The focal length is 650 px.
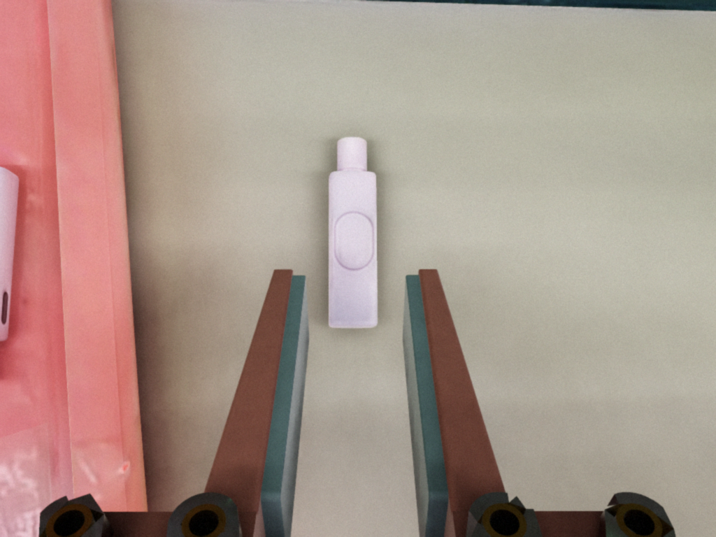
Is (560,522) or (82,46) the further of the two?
(82,46)

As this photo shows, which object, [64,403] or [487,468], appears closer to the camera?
[487,468]

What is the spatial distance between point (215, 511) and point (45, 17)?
16.3 cm

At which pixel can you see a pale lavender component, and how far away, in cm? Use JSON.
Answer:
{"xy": [354, 310], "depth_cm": 18.2}

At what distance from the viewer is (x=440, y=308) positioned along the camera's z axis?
13.5cm

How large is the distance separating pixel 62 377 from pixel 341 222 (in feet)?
0.285

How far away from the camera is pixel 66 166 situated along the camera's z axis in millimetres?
166

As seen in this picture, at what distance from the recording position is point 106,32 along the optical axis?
7.15 inches

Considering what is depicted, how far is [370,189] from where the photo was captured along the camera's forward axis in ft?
0.618

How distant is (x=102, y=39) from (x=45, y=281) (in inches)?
2.68

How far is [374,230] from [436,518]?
0.098m

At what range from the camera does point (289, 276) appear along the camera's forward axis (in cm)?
14.5

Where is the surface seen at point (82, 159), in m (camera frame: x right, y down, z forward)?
(-0.071, -0.028, 0.166)

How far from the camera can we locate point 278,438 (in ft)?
0.353

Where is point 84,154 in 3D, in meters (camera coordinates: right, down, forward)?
(-0.071, -0.029, 0.167)

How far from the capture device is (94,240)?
6.43 inches

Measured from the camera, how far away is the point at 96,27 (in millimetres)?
174

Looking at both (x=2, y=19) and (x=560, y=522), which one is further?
(x=2, y=19)
